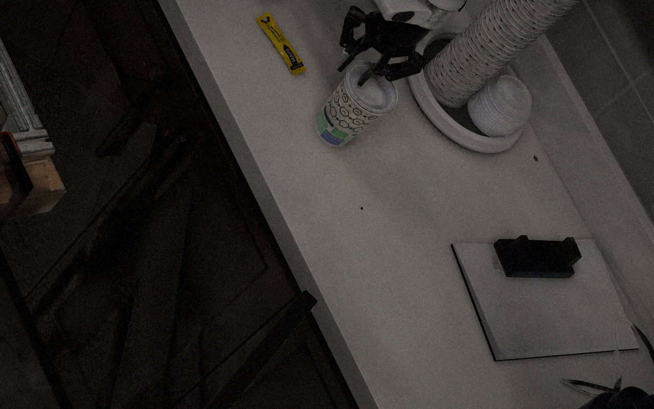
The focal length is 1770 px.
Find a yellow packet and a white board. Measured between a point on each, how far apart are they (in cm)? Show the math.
Yellow packet: at (270, 26), depth ≈ 274.3 cm
White board: at (513, 305), depth ≈ 272.2 cm
Difference in the image plane ≈ 57.0 cm
Depth difference = 274.3 − 272.2 = 2.1 cm
Straight-line distance = √(difference in the image plane² + depth difference²) = √(57.0² + 2.1²) = 57.0 cm
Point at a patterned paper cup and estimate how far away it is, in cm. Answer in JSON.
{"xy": [338, 128], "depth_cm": 265.3}
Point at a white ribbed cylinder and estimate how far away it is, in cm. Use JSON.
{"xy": [499, 97], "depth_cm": 283.2}
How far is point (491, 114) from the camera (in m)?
2.843
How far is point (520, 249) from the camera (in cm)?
273.1
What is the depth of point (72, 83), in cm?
296.2
